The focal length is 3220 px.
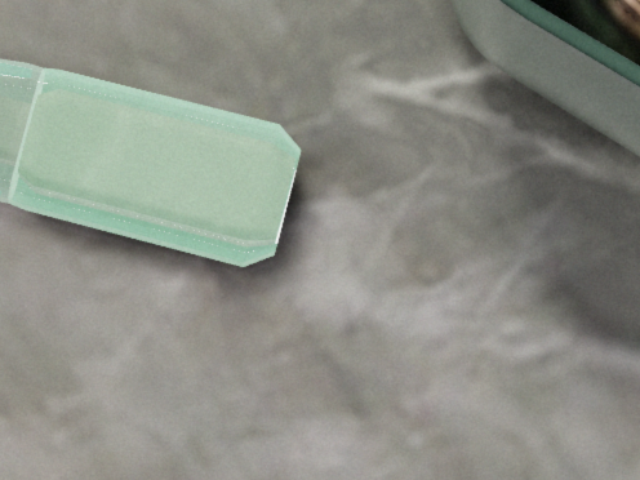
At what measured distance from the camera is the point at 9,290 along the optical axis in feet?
1.949

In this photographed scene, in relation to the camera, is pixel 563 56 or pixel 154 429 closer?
pixel 563 56

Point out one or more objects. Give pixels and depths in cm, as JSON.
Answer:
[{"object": "light green highlighter", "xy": [81, 147], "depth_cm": 58.3}]

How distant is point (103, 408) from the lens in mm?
592

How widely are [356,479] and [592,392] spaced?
47 mm

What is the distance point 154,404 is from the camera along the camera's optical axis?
592 mm

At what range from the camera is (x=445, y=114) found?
0.601 meters

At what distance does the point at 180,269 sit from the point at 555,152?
2.89 inches

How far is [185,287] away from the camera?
1.953ft

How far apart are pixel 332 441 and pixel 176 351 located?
1.31 inches

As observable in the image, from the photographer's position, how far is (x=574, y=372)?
1.956 feet

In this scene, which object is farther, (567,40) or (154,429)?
(154,429)

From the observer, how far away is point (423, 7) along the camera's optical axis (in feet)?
1.981

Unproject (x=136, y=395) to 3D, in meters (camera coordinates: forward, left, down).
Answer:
(0.592, 0.034, 0.029)

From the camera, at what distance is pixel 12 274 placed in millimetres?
594

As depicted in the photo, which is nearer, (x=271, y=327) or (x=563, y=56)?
(x=563, y=56)

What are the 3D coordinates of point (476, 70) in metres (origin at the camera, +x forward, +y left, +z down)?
(0.603, -0.029, -0.032)
